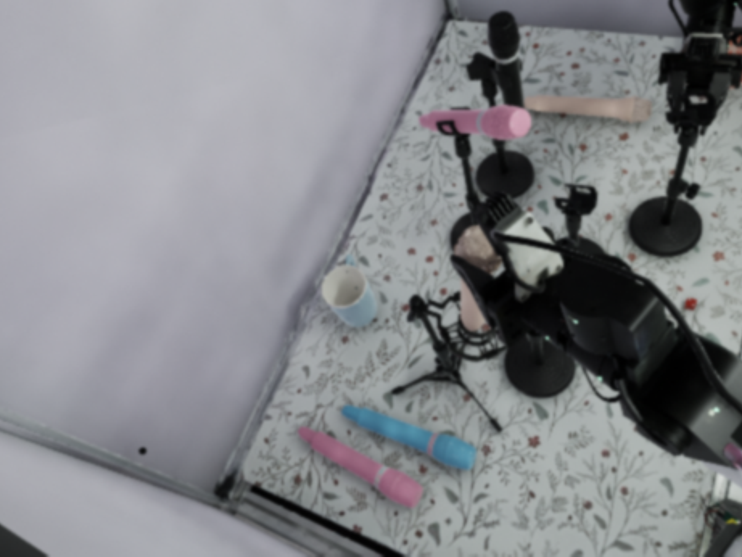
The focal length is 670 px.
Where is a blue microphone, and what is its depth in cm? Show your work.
Position in the image: (428, 443)
Opposite edges: (350, 405), (474, 461)
Size in the image = sqrt((474 - 350)^2 + (461 - 405)^2) = 136 px
Physical size ≈ 22.9 cm
Distance from the camera = focal length * physical size / size in the image = 670 * 22.9 / 136 = 112.8 cm
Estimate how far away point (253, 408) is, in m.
1.243
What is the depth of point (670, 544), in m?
0.934
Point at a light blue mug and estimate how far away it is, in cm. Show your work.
Position in the image: (351, 285)
Opposite edges: (331, 270), (373, 319)
Size in the image = sqrt((373 - 331)^2 + (319 - 270)^2) = 65 px
Physical size ≈ 12.1 cm
Distance from the camera = focal length * physical size / size in the image = 670 * 12.1 / 65 = 124.7 cm
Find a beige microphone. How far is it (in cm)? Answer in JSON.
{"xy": [578, 102], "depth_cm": 129.8}
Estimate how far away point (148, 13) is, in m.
0.802
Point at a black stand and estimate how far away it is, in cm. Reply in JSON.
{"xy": [647, 229], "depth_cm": 114.2}
